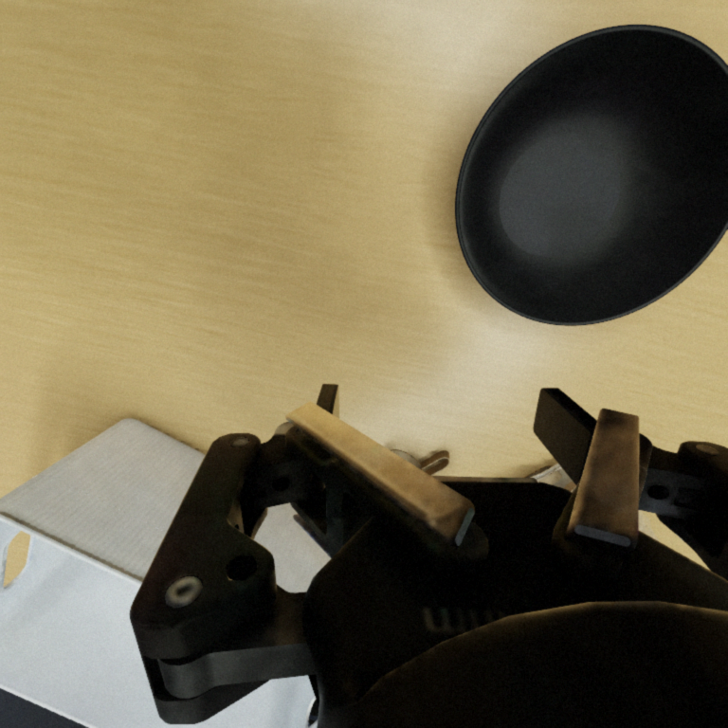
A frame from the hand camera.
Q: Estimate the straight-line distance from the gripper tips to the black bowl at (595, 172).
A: 24.1 cm
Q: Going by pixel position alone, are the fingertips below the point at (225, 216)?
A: yes
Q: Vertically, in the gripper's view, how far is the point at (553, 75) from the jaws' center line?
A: up 16.1 cm
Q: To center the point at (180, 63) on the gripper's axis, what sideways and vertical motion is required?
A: left 18.0 cm, then up 19.1 cm
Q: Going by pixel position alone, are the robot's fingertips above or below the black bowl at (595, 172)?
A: below
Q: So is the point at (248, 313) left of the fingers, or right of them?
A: left
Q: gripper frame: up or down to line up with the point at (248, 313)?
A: down
